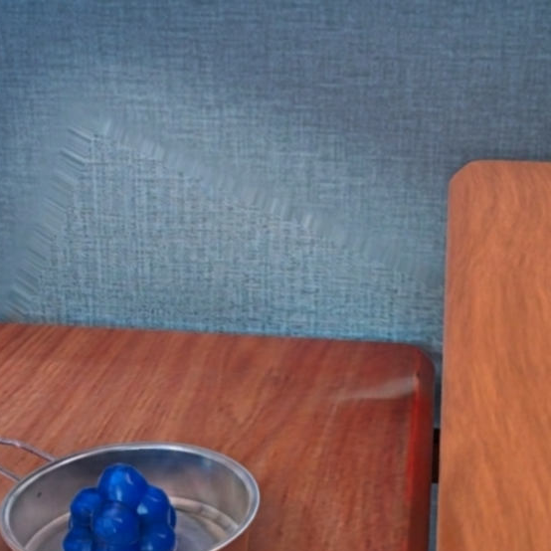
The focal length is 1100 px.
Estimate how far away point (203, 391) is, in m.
0.590
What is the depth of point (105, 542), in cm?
42.0
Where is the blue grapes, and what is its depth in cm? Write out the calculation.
Location: (120, 508)
Edges: (69, 516), (176, 516)
Size in the image = 176 - 69 = 107 px
True size: about 4.3 cm
Distance = focal length * true size / size in the image = 1100 * 4.3 / 107 = 44.2 cm
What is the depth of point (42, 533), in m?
0.454
